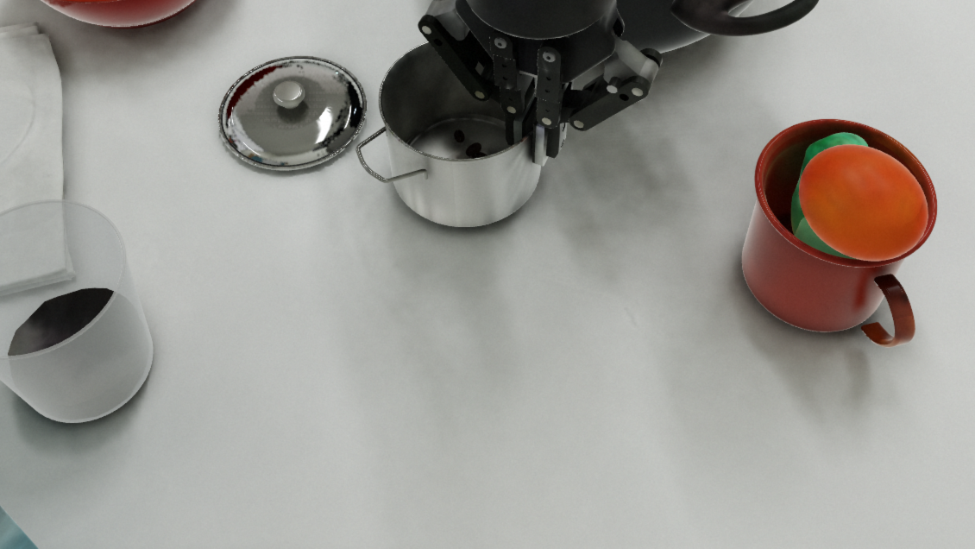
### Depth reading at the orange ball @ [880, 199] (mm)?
~500 mm

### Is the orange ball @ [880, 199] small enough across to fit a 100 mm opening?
yes

